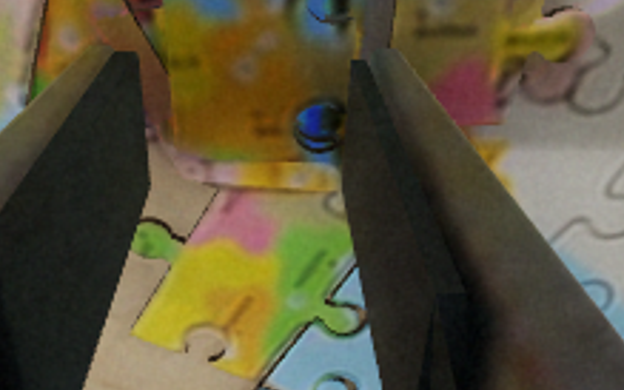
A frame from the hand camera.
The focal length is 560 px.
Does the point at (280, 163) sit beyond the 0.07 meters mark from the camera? Yes.
